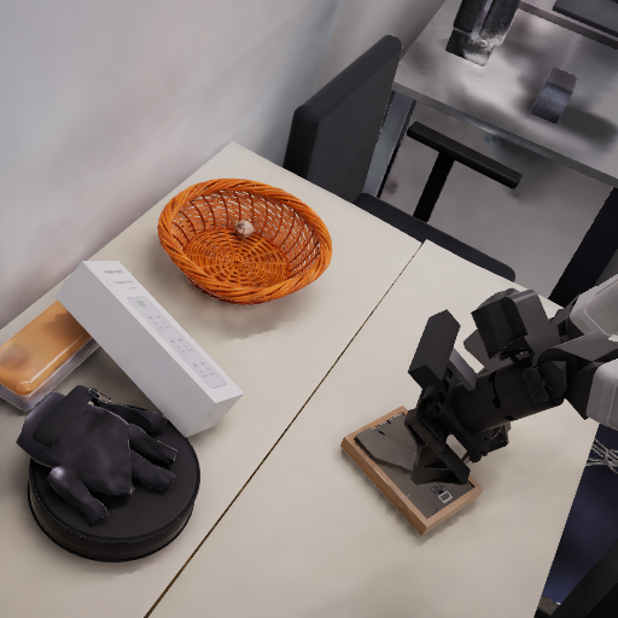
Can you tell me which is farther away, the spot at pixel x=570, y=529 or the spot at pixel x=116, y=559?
the spot at pixel x=570, y=529
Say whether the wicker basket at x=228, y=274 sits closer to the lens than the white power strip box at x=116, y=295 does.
no
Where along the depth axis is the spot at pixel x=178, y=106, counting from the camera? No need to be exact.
1.5m
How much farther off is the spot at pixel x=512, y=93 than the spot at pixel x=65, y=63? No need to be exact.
1.1m
